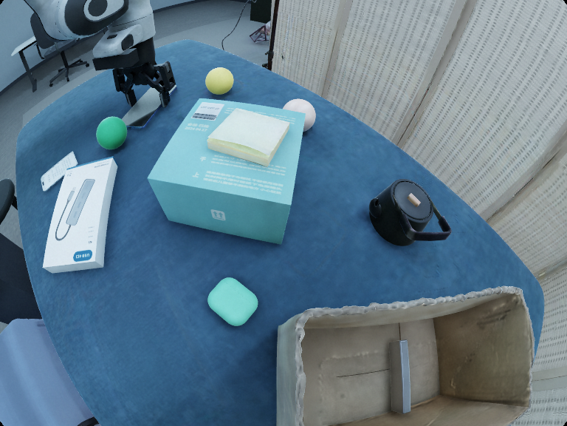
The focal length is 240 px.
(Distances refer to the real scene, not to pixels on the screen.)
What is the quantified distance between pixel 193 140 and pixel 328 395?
1.117 ft

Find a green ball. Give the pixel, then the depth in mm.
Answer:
(108,131), 331 mm

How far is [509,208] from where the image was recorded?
0.56m

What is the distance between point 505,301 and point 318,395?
0.23m

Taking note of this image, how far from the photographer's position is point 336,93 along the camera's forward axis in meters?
1.11

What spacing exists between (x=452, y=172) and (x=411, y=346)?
0.76m

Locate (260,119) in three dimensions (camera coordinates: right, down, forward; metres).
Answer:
(-0.029, -0.117, 0.286)

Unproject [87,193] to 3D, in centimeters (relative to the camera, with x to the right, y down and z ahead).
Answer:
(-31.1, -3.1, 29.6)

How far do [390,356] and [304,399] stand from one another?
117mm

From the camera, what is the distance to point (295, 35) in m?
1.07

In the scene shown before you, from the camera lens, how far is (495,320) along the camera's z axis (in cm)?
17.6

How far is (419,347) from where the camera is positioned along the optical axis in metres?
0.25

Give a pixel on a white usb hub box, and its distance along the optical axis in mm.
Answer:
(76,252), 246 mm

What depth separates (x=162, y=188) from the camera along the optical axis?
0.25m

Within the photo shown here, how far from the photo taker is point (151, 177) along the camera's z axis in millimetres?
237

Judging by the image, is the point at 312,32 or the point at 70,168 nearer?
the point at 70,168

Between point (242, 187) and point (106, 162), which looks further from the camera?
point (106, 162)

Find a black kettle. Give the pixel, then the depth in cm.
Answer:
[387,224], 32.4 cm

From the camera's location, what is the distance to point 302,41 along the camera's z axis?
3.510ft

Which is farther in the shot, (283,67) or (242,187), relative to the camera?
(283,67)
